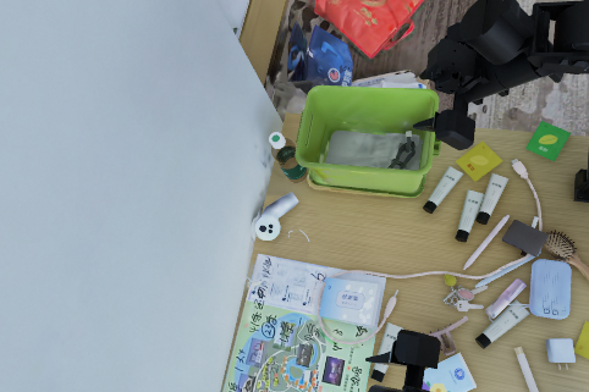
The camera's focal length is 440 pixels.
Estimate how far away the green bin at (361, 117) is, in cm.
92.4
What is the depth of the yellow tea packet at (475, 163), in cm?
94.5
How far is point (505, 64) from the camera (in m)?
0.565
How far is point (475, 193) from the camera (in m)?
0.936
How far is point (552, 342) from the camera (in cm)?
80.8
